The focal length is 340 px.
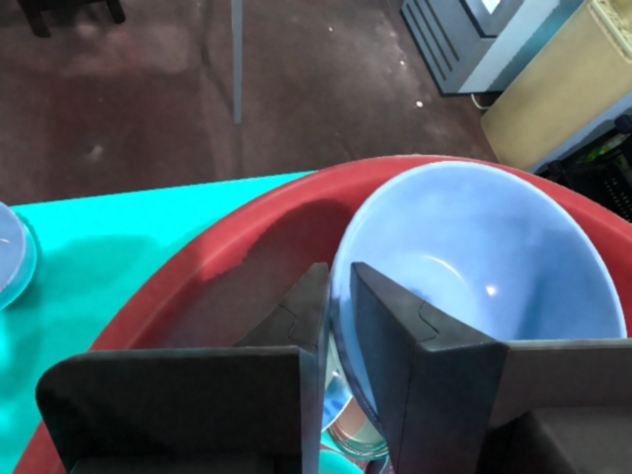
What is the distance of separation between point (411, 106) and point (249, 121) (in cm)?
66.7

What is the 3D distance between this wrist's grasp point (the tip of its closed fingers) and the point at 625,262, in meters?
0.228

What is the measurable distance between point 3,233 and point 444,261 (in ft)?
1.093

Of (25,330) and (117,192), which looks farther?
(117,192)

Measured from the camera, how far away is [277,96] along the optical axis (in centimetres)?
128.3

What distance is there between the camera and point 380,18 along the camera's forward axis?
1582 mm

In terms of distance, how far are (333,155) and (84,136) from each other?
2.610 ft

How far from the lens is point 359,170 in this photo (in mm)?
194

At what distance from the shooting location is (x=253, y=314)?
23.2 cm

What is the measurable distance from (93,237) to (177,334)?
0.193 metres

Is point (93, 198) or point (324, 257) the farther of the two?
point (93, 198)

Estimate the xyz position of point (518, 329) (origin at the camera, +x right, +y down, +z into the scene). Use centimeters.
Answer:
(8.0, 3.7, 13.6)

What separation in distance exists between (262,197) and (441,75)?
1.512 m

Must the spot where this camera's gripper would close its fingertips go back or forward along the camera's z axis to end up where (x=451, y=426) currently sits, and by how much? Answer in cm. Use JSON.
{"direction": "back", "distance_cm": 6.3}

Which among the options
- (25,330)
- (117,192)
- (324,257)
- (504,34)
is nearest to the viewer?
(324,257)

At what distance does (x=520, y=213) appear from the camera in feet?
0.414

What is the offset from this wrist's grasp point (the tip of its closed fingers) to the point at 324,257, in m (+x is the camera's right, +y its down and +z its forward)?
(-0.001, 0.001, 0.128)

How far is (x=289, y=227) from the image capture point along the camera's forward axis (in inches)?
7.40

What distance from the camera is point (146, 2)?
132.5 cm

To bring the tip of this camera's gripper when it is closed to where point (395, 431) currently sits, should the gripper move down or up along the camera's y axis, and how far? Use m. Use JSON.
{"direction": "down", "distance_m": 0.028}

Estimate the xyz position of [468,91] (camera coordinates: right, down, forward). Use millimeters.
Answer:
(649, -619, 1464)

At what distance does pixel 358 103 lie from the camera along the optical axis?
1.354 meters

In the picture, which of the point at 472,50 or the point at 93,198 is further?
the point at 472,50

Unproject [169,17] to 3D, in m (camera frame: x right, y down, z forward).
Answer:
(-0.563, -0.843, 1.321)

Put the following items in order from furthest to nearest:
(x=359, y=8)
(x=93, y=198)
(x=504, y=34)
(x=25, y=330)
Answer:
(x=359, y=8)
(x=504, y=34)
(x=93, y=198)
(x=25, y=330)

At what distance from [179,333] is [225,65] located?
52.91 inches

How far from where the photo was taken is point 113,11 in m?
1.214
